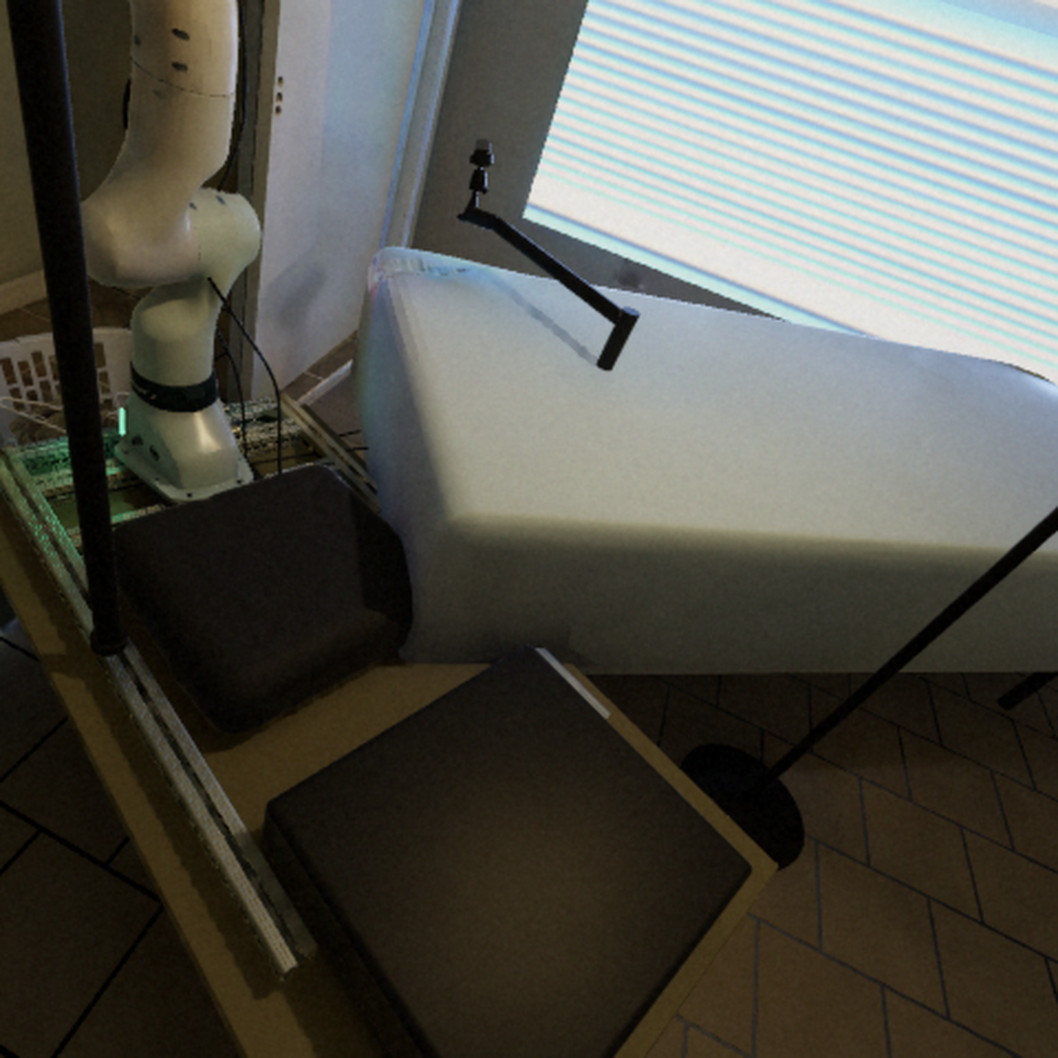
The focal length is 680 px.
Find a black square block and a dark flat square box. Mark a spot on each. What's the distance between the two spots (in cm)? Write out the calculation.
Black square block: at (307, 611), depth ≈ 82.7 cm
Dark flat square box: at (580, 882), depth ≈ 68.3 cm
Gap across the image ≈ 39.7 cm
Depth gap = 82.7 - 68.3 = 14.4 cm
Straight-line distance = sqrt(gap across the image^2 + depth gap^2) = sqrt(39.7^2 + 14.4^2) = 42.2 cm
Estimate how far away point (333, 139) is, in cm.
168.6
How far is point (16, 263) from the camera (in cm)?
197.4
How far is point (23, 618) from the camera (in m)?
0.851
